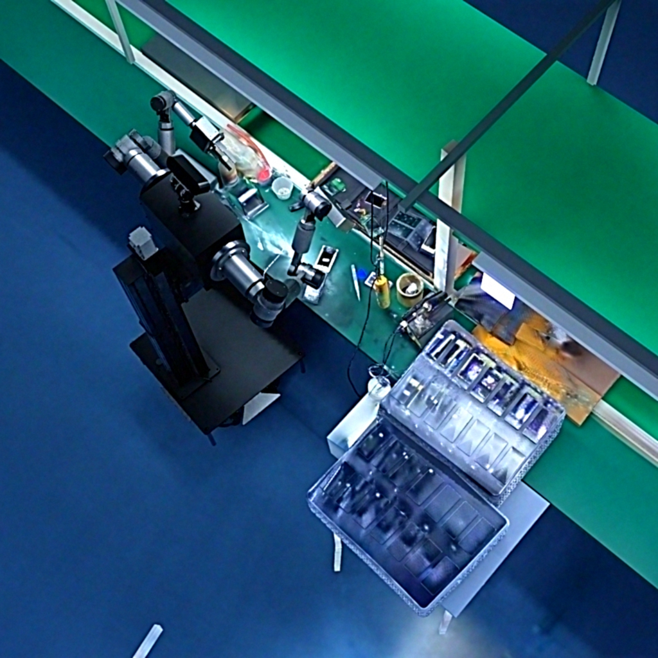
Compute the depth of the metal fixture at (247, 202) in camera coordinates. A rough figure will do. Tell me briefly. Roughly 3.7 m.
Need depth of the tan tube cup at (416, 279) from the camera. A rough figure will do. Answer in a sentence. It's roughly 3.4 m from the lens.
Estimate depth: the spot at pixel (419, 522). A rough figure will do. Answer in a sentence. Its depth is about 3.0 m.
What distance separates the spot at pixel (371, 243) from the camera? A rough figure will do. Tell me briefly. About 3.0 m from the camera.
Say whether the spot at pixel (284, 247) is located less than 2 m from the camera that shot this. No
is the spot at pixel (435, 368) closer than 6 m to the camera Yes
how about the spot at pixel (338, 461), is it farther than 4.5 m from the camera No
How far off is the spot at pixel (410, 330) from whoever took this picture? A rough figure will do. Tell me briefly. Around 3.3 m.
